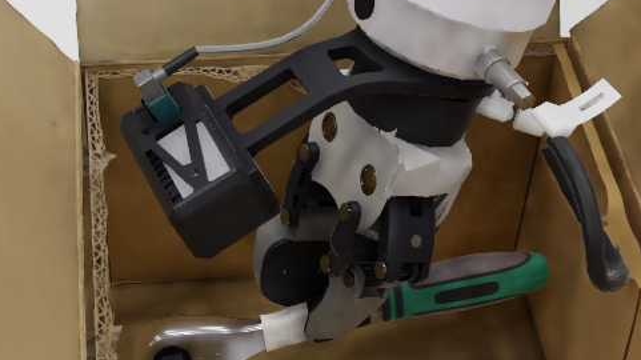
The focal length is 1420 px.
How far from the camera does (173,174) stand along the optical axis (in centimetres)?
53.6

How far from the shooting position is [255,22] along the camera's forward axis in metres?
0.658

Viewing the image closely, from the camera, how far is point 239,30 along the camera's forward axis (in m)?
0.658

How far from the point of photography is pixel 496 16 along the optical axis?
0.538 m

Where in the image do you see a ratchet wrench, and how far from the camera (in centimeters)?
[199,350], 63.6 centimeters

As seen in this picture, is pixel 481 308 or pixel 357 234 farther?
pixel 481 308

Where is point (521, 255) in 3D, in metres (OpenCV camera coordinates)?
(0.096, 0.036, 0.683)

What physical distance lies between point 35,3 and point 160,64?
0.300 meters

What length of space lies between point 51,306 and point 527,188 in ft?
0.993

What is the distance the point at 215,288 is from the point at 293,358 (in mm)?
61

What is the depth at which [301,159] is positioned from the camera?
62.6 centimetres

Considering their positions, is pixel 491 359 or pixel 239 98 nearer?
pixel 239 98

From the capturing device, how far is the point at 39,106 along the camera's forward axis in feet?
1.951

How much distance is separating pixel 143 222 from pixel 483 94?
222mm

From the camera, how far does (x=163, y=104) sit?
54.6 cm

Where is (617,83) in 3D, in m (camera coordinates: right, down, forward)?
(0.133, -0.043, 0.640)

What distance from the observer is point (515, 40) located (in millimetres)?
557
